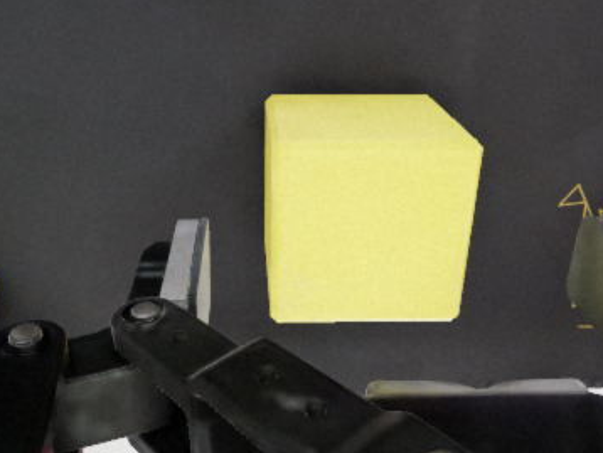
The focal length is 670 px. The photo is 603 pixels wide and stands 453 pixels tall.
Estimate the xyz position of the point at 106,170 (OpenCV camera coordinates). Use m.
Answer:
(-0.061, -0.017, 0.206)

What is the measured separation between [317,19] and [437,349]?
12.3cm

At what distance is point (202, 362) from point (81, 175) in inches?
4.99

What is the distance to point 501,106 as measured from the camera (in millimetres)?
208

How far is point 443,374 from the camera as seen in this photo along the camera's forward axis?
24.8cm

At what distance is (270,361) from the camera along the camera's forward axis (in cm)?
9.0

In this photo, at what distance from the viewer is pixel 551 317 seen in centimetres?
24.1

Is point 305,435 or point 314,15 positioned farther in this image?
point 314,15

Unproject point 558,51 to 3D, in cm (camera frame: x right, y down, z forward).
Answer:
(7.5, -5.1, 20.2)

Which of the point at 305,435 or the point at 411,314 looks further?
the point at 411,314

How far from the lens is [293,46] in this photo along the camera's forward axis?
195 mm

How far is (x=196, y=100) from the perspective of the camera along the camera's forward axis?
199 millimetres

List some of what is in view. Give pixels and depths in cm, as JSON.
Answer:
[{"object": "yellow cube", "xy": [379, 170], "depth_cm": 15.9}]

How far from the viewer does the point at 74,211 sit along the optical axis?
0.210 meters

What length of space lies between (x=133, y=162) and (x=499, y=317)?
0.136 metres

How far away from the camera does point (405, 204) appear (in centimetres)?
16.3

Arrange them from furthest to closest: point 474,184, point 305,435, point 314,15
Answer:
1. point 314,15
2. point 474,184
3. point 305,435
